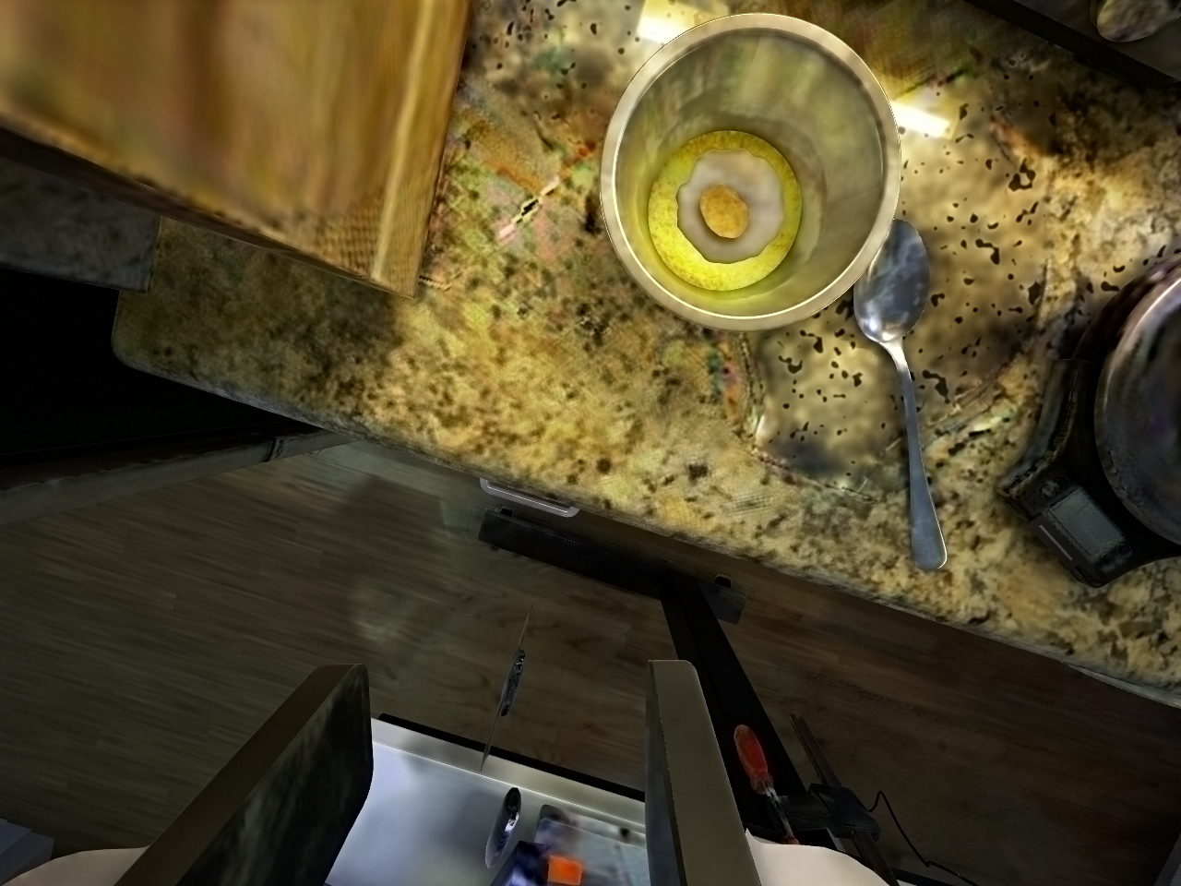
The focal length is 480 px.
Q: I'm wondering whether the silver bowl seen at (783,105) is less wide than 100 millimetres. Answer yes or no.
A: No
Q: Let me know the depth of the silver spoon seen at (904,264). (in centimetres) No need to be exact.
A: The silver spoon seen at (904,264) sits about 27 centimetres away.
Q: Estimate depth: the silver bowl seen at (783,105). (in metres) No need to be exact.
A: Estimated at 0.25 metres.
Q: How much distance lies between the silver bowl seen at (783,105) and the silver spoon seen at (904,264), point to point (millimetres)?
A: Somewhere around 106 millimetres.
